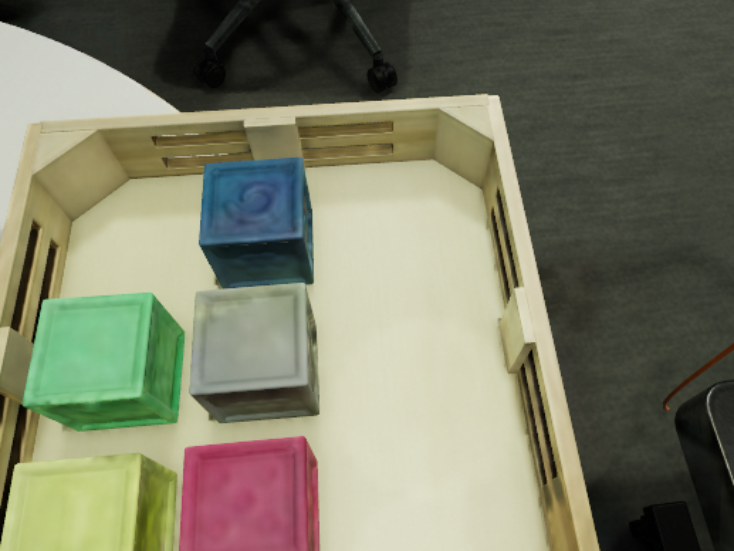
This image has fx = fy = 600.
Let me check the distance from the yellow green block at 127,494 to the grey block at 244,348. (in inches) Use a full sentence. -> Taking depth into account, the yellow green block at 127,494 and the grey block at 244,348 are 3.1in apart.
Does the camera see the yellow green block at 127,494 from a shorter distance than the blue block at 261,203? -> yep
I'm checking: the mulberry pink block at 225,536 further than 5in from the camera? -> yep
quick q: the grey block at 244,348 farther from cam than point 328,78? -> nope
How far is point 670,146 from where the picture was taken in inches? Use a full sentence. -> Point 670,146 is at a depth of 53.3in.
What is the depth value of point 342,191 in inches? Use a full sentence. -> The camera sees point 342,191 at a depth of 15.6in.
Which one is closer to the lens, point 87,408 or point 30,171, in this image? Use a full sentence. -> In the depth comparison of point 87,408 and point 30,171, the closer one is point 87,408.
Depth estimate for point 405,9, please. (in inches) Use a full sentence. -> Relative to the camera, point 405,9 sits at a depth of 63.0in.
